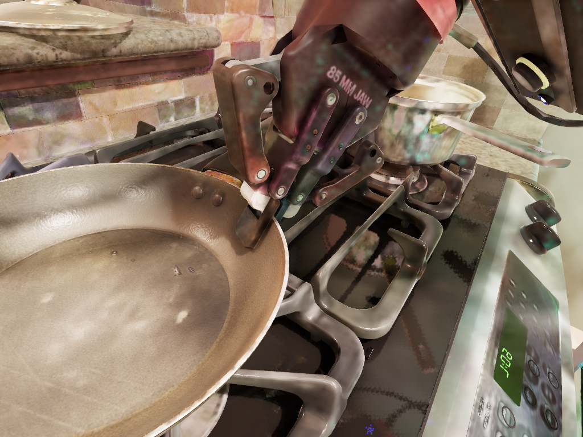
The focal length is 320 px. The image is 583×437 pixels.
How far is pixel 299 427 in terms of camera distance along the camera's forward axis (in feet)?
0.620

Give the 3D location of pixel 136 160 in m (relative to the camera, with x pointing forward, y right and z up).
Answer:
(0.394, -0.191, 0.072)

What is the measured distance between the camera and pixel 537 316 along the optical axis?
1.163 feet

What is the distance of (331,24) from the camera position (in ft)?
0.473

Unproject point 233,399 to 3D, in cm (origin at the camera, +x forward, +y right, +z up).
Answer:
(22.3, -4.1, -12.6)

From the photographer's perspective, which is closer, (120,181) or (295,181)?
(295,181)

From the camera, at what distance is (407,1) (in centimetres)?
13.8

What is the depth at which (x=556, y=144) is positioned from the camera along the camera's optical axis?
30.37 inches

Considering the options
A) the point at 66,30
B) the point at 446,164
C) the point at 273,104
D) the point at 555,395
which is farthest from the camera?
the point at 446,164

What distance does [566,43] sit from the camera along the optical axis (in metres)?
0.118

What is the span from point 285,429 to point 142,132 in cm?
45.6

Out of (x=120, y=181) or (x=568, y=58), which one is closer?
(x=568, y=58)

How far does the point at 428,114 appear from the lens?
1.270ft

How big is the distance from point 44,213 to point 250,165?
0.156 meters

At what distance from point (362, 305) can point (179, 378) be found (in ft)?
0.634

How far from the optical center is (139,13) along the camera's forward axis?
25.80 inches

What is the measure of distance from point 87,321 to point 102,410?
0.169 feet
